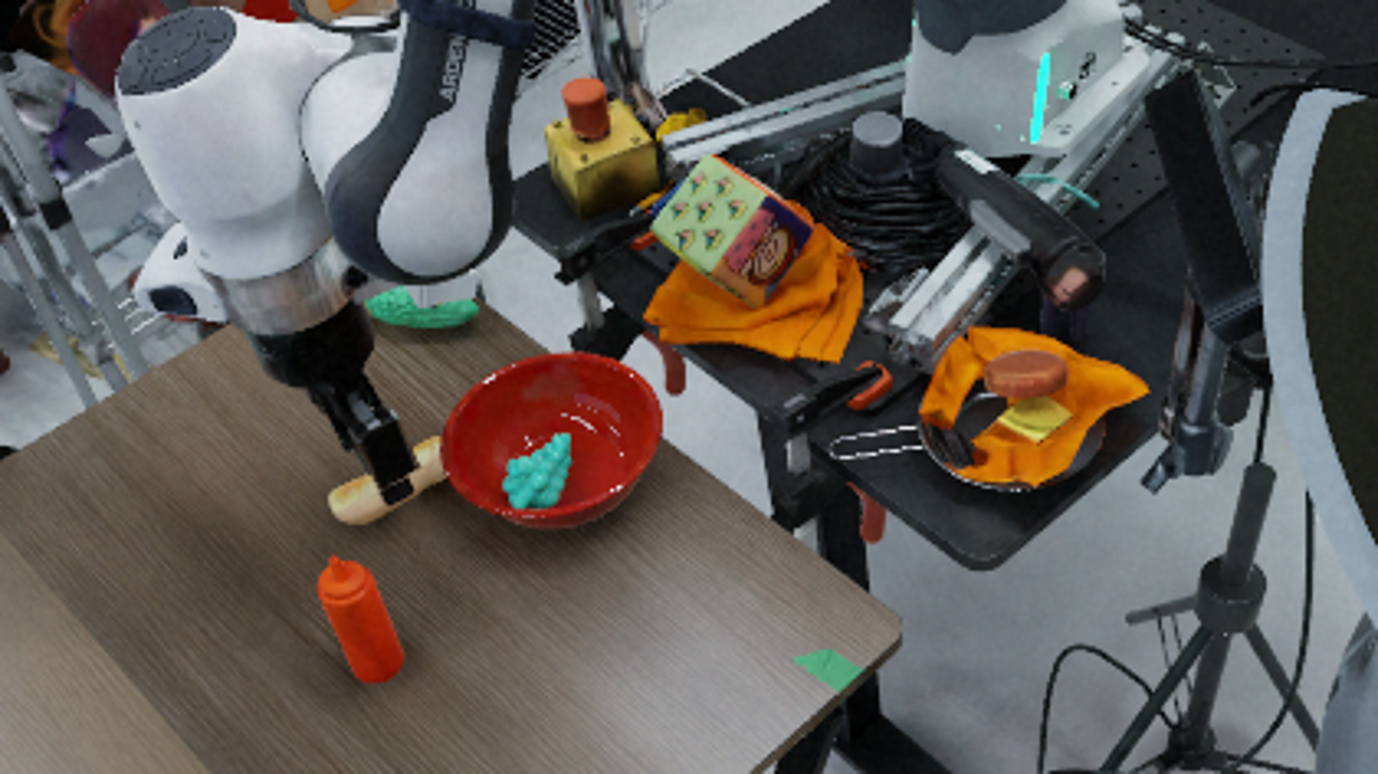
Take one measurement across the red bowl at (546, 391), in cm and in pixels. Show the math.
True size: about 15.8 cm
Edge pixels: (440, 439), (658, 439)
Apparent size = 658 - 440 = 218 px
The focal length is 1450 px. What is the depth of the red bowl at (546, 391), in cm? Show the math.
Depth = focal length * true size / apparent size = 1450 * 15.8 / 218 = 105.1 cm
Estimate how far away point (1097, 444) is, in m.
1.047
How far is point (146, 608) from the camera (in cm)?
102.9
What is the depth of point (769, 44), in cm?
141.5
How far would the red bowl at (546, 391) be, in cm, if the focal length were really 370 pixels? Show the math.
Depth = focal length * true size / apparent size = 370 * 15.8 / 218 = 26.8 cm
